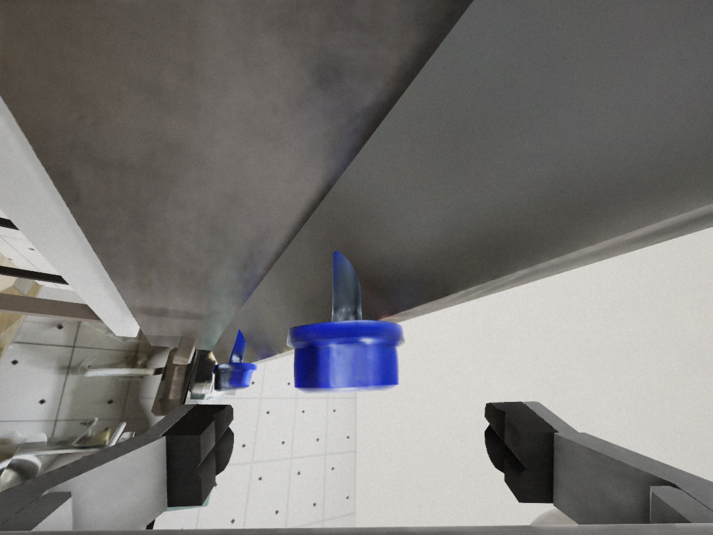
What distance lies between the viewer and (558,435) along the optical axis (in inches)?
2.51

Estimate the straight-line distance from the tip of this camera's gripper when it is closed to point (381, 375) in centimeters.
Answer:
1.7

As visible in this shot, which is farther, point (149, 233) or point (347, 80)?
point (149, 233)

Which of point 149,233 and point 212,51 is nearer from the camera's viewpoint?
point 212,51

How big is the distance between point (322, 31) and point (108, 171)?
0.354 ft

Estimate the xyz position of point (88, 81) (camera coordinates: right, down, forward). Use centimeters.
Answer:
(-8.1, -5.6, 8.0)

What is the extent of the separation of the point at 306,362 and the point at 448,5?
0.11m

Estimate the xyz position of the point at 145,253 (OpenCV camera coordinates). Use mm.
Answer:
(-142, -10, 179)

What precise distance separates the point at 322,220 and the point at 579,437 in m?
0.11

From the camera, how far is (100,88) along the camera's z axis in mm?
82

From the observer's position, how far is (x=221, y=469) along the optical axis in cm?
7.6

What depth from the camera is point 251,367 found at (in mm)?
303

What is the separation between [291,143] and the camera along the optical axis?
0.10m

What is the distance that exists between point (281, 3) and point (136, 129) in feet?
0.23

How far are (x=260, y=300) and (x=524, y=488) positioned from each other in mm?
204

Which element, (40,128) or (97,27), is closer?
(97,27)

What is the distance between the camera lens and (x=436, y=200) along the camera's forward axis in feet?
0.26

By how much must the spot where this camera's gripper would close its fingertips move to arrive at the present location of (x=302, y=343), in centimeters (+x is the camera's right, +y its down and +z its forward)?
(-2.1, -2.1, 1.4)

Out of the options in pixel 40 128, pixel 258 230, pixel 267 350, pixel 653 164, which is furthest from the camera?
pixel 267 350

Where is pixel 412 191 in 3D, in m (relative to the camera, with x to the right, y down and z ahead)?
(0.018, -0.024, 0.084)

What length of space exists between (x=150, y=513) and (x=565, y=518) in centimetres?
30.9

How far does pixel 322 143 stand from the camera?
9.9 centimetres

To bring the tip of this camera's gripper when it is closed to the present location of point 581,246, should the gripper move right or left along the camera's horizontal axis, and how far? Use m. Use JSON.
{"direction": "right", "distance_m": 0.049}

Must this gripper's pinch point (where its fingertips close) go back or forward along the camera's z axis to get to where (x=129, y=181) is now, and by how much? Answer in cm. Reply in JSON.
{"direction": "forward", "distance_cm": 3.4}

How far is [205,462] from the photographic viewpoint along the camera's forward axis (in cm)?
6.8

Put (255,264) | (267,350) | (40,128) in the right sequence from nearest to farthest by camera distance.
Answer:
(40,128)
(255,264)
(267,350)

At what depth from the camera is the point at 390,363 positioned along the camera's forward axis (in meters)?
0.10
